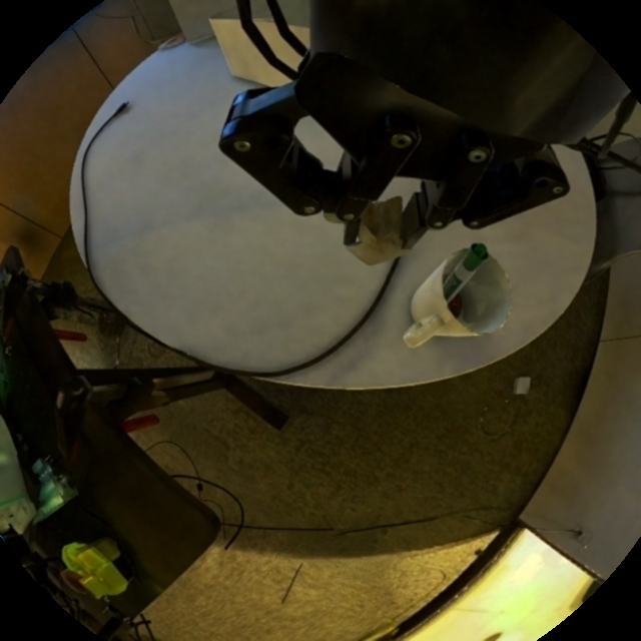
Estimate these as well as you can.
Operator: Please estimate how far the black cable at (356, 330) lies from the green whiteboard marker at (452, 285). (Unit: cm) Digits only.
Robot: 11.7
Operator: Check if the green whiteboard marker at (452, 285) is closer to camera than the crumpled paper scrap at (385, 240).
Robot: No.
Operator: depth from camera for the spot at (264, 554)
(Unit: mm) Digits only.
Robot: 890
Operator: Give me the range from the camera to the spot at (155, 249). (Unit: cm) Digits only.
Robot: 32.5
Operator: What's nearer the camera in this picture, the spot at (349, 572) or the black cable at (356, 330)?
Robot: black cable at (356, 330)
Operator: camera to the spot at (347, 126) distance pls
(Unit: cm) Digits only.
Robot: 6.4
